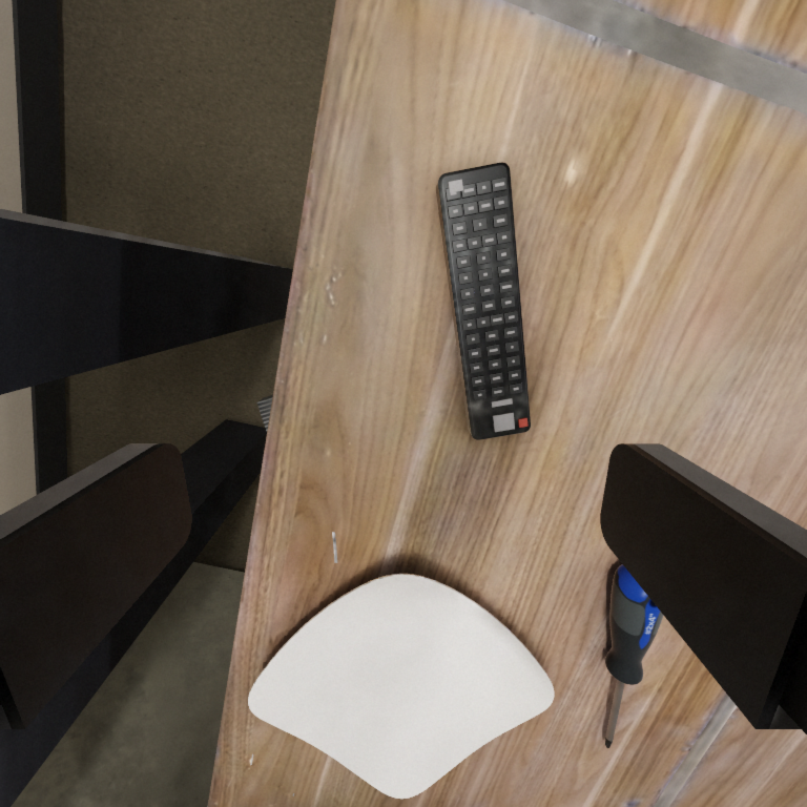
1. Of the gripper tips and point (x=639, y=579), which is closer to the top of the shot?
the gripper tips
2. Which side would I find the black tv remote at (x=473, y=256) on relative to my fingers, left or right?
right
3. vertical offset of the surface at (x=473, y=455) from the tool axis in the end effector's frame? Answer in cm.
down by 8 centimetres
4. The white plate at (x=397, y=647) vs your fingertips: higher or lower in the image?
lower
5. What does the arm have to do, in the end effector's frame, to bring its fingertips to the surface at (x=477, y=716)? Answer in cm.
right by 7 centimetres, down by 34 centimetres, forward by 18 centimetres
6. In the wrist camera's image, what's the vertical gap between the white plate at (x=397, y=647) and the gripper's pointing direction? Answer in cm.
down by 26 centimetres
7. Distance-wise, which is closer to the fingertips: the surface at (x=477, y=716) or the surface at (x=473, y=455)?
the surface at (x=473, y=455)
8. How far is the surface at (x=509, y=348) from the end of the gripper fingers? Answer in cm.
~18 centimetres
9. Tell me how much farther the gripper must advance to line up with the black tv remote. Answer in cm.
~17 centimetres
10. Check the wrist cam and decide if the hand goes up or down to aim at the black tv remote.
up
